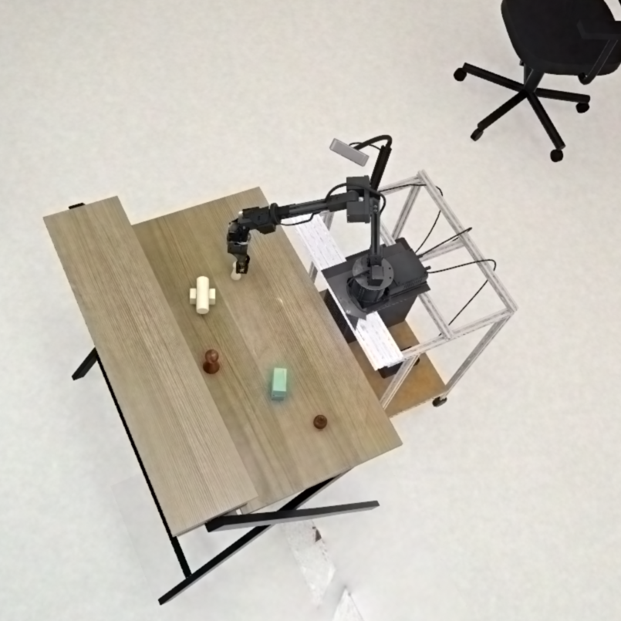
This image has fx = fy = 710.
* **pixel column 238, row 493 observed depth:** 1.40 meters.
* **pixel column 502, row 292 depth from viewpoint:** 1.91 meters.
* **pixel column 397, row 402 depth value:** 2.30 meters.
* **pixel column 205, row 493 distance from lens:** 1.39 meters.
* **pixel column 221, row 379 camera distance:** 1.66 meters.
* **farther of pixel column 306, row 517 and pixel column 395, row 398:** Pixel column 395, row 398.
